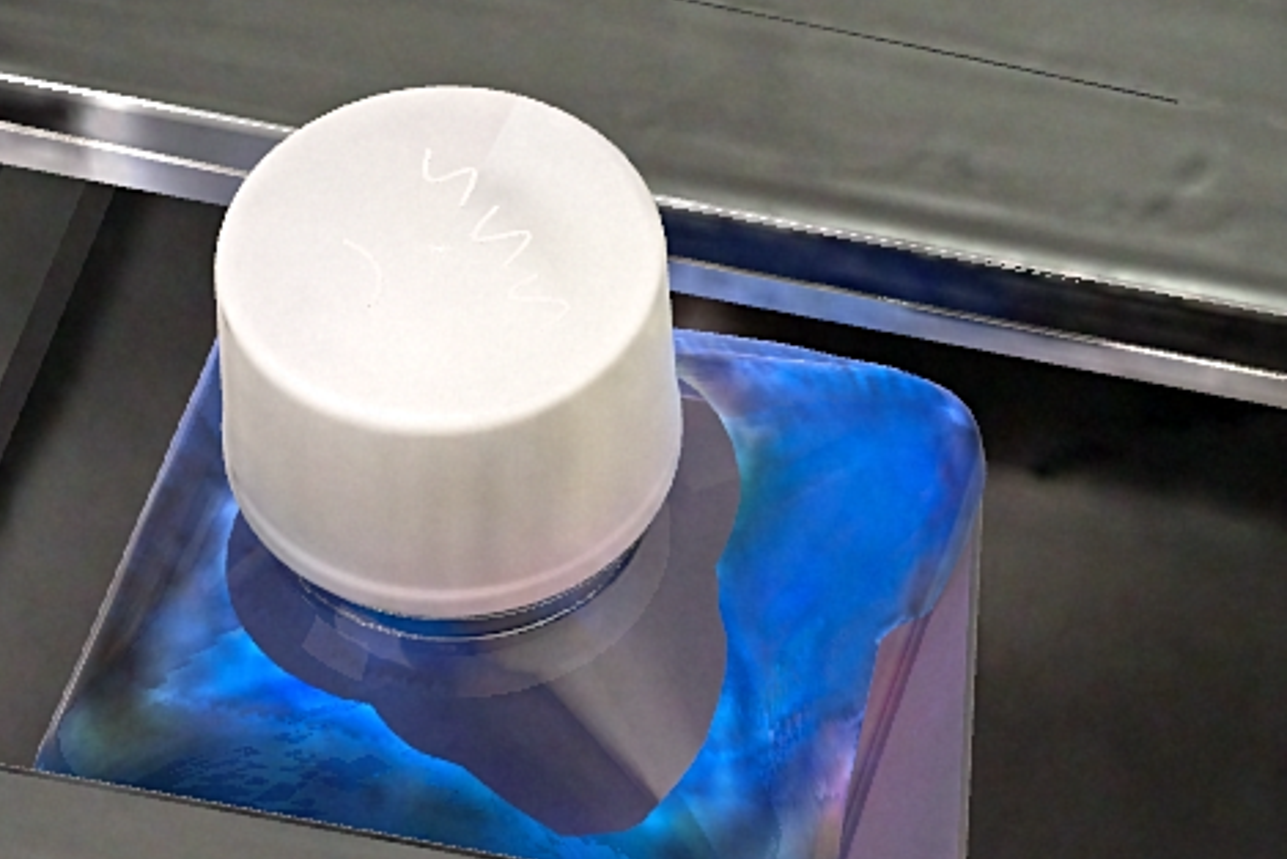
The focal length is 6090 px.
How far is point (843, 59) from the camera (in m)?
0.575
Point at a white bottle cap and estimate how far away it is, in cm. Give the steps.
Location: (541, 418)
Edge pixels: (435, 87), (461, 616)
Apparent span = √((461 - 435)² + (616 - 87)²) = 530 px
Actual span ≈ 4.6 cm
Distance = focal length × actual span / apparent span = 6090 × 4.6 / 530 = 52.9 cm
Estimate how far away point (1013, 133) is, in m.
0.569
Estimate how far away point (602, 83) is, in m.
0.575
